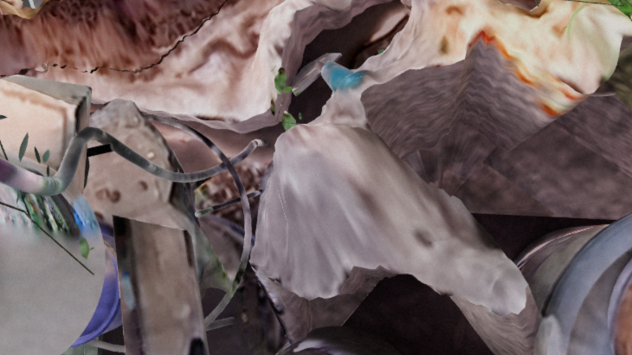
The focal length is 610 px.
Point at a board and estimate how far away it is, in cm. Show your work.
Location: (151, 346)
Endpoints: (121, 308), (200, 301)
Apparent size = √((200 − 121)² + (308 − 301)²) = 79 px
Physical size ≈ 4.8 cm
Depth = focal length × physical size ÷ apparent size = 610 × 4.8 ÷ 79 = 37.1 cm
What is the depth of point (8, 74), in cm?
74.2
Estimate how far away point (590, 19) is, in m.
0.40
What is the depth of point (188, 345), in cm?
35.3
